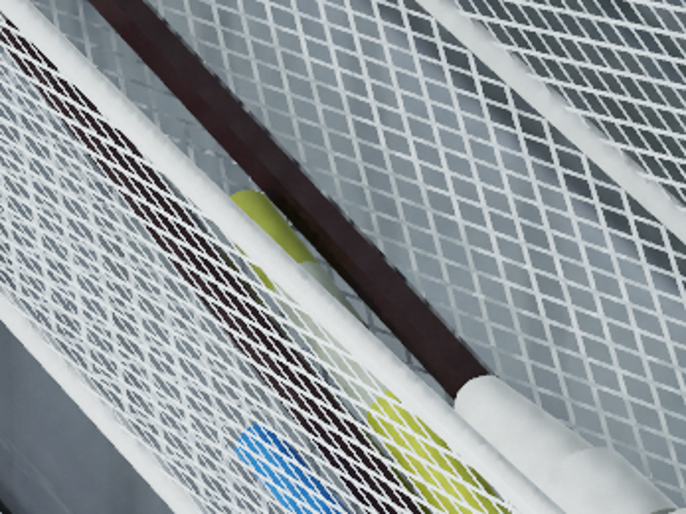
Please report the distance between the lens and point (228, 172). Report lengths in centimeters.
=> about 95.0 centimetres
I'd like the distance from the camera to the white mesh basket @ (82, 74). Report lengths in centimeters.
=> about 56.8 centimetres
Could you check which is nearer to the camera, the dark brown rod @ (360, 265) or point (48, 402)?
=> the dark brown rod @ (360, 265)
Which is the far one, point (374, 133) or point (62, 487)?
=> point (62, 487)
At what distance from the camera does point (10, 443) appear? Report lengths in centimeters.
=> about 113.1 centimetres
